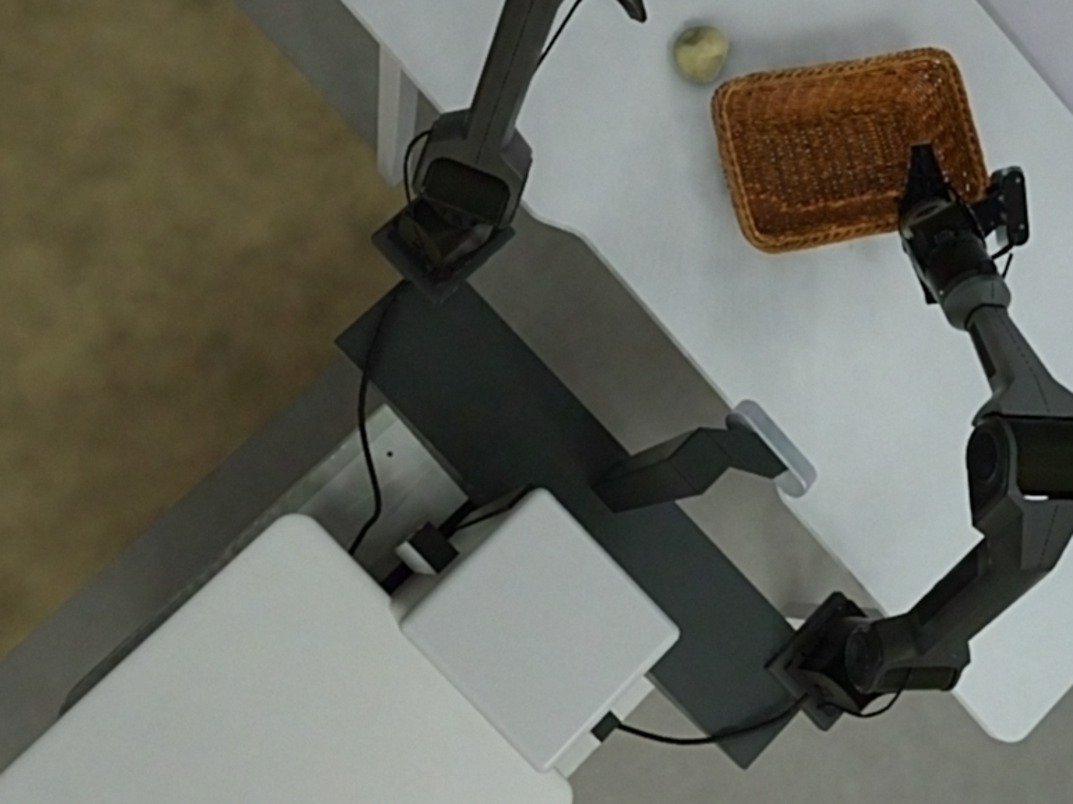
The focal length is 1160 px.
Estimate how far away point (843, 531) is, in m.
1.301
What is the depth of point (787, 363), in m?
1.307
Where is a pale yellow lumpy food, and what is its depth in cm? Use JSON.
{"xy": [705, 45], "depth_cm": 127.1}
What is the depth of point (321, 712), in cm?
119.7
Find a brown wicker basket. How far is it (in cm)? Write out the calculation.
Pixel: (809, 97)
Endpoints: (833, 61), (867, 235)
Apparent span = √((867 - 833)² + (235 - 61)²) = 177 px
Physical span ≈ 19.2 cm
Depth = focal length · physical span / apparent span = 1160 · 19.2 / 177 = 125.8 cm
